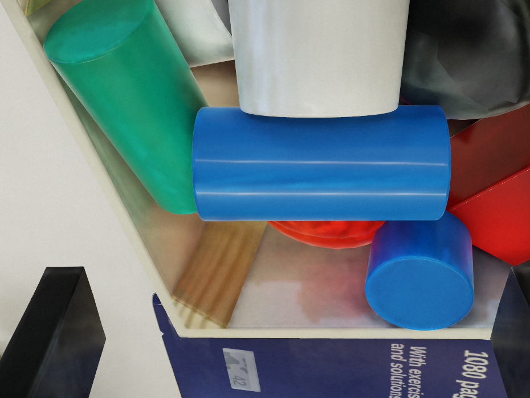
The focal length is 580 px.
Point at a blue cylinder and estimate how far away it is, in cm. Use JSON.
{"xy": [406, 274], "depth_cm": 15.7}
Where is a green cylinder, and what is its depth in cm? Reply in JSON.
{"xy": [145, 115], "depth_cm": 14.3}
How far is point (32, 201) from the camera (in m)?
0.268
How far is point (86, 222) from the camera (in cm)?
26.8
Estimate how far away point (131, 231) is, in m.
0.172
